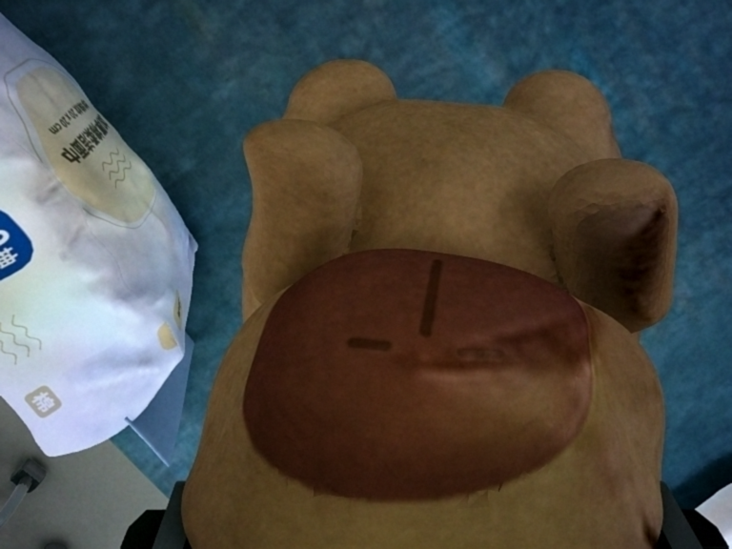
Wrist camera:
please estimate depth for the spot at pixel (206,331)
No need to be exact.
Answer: about 50 centimeters
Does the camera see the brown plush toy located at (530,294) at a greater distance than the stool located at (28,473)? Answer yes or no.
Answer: no
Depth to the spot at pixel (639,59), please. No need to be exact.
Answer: about 46 centimeters
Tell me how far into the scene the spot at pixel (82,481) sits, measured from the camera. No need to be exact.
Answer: about 141 centimeters
